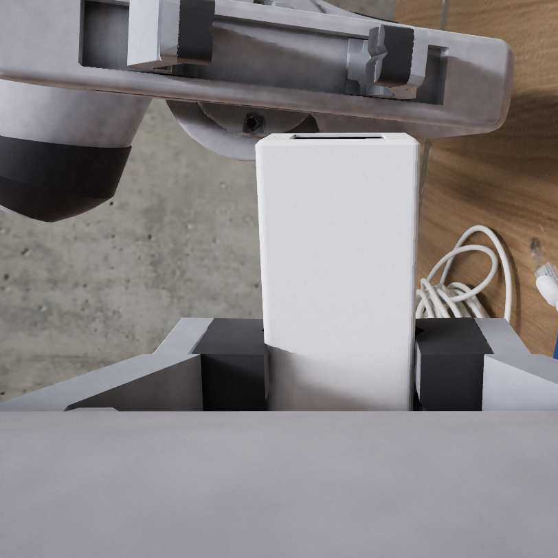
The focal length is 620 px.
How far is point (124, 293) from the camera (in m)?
0.873
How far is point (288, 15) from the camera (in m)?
0.224
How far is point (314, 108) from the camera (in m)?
0.236
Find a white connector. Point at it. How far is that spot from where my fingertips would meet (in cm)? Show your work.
Where the fingertips would meet: pixel (344, 359), depth ~ 10.0 cm
White connector: pixel (316, 207), depth ~ 7.9 cm
Ahead = object depth - fingertip depth = 7.9 - 10.0 = -2.1 cm
Right of the fingertips ~ -0.3 cm
Down from the fingertips ~ -2.4 cm
Total distance = sqrt(ahead**2 + right**2 + down**2) = sqrt((-2.1)**2 + (-0.3)**2 + (-2.4)**2) = 3.2 cm
